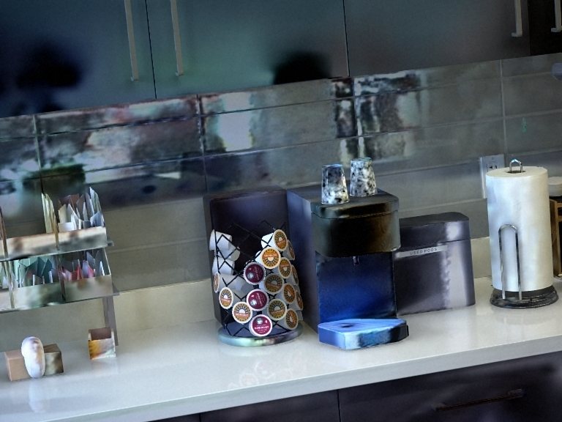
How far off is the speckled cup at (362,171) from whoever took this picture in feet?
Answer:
Around 11.3 feet
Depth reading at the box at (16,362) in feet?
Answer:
Around 11.0 feet
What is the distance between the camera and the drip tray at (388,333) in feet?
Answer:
Around 11.1 feet
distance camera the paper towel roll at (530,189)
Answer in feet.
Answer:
Around 11.6 feet
